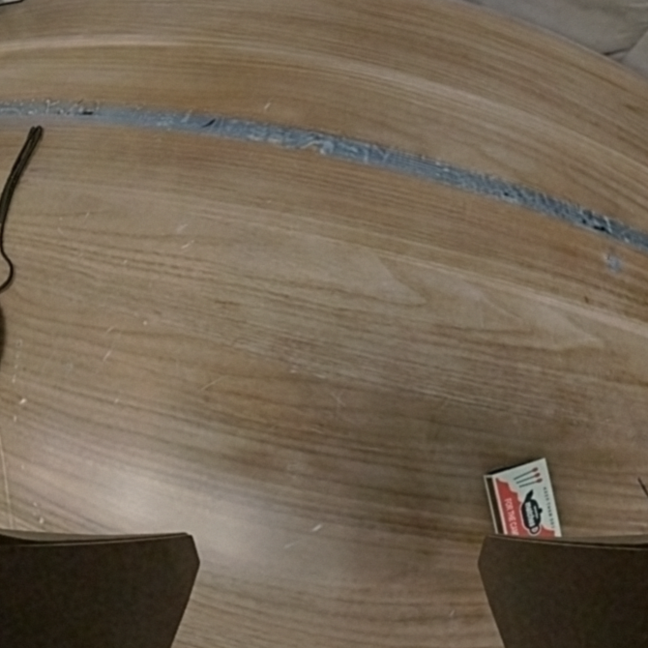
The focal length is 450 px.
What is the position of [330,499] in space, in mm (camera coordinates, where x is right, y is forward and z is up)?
(3, 229, -94)

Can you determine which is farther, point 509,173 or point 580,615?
point 509,173

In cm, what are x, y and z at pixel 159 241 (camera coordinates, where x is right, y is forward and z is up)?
(-10.6, 27.3, 5.4)

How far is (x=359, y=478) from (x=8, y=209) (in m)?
0.315

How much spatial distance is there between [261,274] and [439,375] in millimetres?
122

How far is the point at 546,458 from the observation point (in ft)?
0.787

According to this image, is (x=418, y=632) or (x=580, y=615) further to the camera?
(x=418, y=632)

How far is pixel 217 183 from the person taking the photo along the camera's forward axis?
11.37 inches

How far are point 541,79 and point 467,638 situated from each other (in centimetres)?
45.5

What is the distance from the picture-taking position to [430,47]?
34.9 cm

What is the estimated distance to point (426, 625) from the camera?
0.207m

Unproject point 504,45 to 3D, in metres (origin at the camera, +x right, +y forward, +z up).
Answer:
(0.174, 0.361, 0.277)

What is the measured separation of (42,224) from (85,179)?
1.80 inches

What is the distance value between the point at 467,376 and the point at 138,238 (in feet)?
0.735

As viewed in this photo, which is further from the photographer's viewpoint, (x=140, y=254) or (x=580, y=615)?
(x=140, y=254)

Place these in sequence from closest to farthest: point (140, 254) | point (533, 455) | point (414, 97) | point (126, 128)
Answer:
point (533, 455)
point (140, 254)
point (126, 128)
point (414, 97)

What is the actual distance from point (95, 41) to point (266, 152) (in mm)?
248

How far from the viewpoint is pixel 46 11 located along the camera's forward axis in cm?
36.8

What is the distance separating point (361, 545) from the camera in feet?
0.727

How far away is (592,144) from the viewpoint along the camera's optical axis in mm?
325

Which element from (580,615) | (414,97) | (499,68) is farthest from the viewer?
(499,68)

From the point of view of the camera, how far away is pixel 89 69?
32.8 cm

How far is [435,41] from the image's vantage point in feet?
1.160
